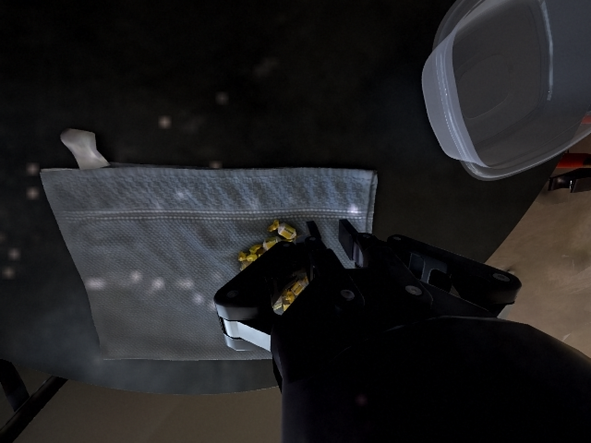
the sweet at (283, 228) left-right offset from the jaws: 41 mm to the left
side offset from the jaws to the surface at (405, 193): 125 mm to the right
approach-axis distance from the gripper tips to the sweet at (283, 228): 66 mm
closer_to_gripper the surface at (298, 119) vs the surface at (193, 279): the surface at (298, 119)
the surface at (405, 193) z distance from camera: 249 mm
